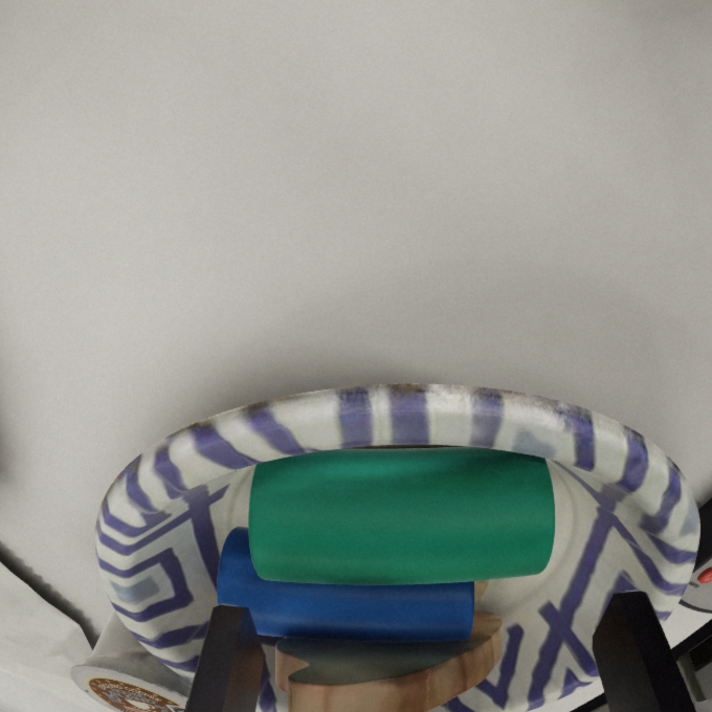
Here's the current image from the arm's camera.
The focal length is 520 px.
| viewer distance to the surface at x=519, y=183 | 4 in |
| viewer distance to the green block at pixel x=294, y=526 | 4 in |
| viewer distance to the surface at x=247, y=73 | 4 in |
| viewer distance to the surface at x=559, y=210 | 4 in |
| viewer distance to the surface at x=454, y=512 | 4 in |
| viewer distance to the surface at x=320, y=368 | 5 in |
